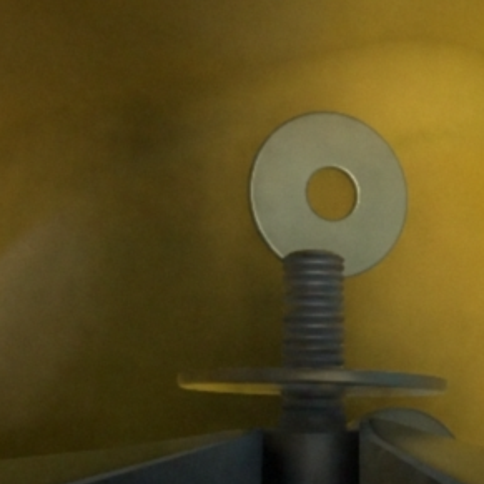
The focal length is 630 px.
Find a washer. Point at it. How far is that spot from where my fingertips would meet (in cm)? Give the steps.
Where the fingertips would meet: at (313, 471), depth ~ 7.8 cm
Washer: at (358, 383), depth ~ 6.2 cm
Forward = object depth - fingertip depth = 6.2 - 7.8 = -1.6 cm
Right of the fingertips ~ 0.5 cm
Down from the fingertips ~ -1.6 cm
Total distance = sqrt(forward**2 + right**2 + down**2) = sqrt((-1.6)**2 + 0.5**2 + (-1.6)**2) = 2.3 cm
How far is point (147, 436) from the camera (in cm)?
10.2
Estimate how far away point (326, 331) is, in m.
0.07
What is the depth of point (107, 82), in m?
0.10
